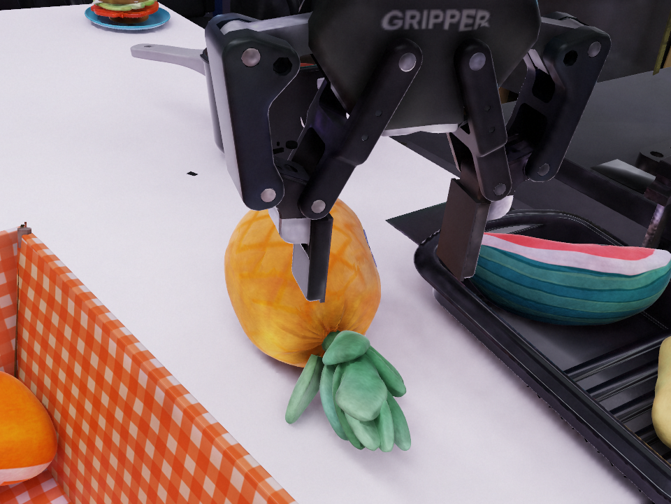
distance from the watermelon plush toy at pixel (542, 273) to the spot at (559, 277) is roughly 0.010 metres
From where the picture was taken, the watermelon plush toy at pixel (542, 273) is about 0.407 metres away.
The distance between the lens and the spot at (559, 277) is 0.405 metres.
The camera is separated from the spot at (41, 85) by 0.680 metres.
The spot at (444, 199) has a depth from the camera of 0.568 metres.
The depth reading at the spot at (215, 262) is 0.462 metres.
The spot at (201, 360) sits 0.384 metres from the camera.
